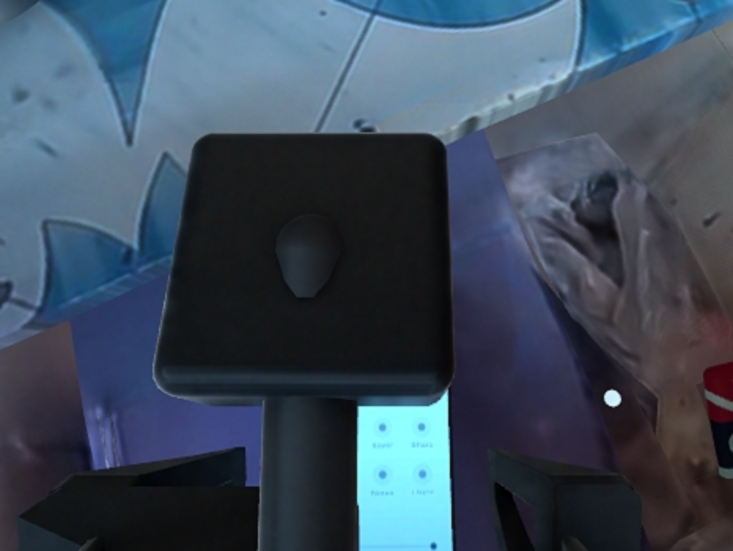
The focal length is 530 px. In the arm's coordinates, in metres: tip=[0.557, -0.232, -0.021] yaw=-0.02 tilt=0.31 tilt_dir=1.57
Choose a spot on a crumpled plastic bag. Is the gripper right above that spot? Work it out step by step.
Crumpled plastic bag: at (589, 222)
Going straight down, the gripper lands at: (369, 458)
Gap right in the image ≈ 0.102 m
Gap up in the image ≈ 0.102 m
Image right, in the arm's axes = (cos(yaw), sin(yaw)) = (cos(-0.02), sin(-0.02)) = (1.000, -0.020)
Image up, in the arm's axes = (-sin(yaw), cos(yaw)) = (0.020, 1.000)
Move = gap right × image right + gap up × image up = 0.102 × (1.000, -0.020) + 0.102 × (0.020, 1.000) = (0.104, 0.100) m
Goal = tip + move = (0.557, -0.232) + (0.104, 0.100) = (0.661, -0.132) m
Length of the move = √(0.104² + 0.100²) = 0.144 m
Lined up (within 0.02 m)? 0.144 ≥ 0.02, so no
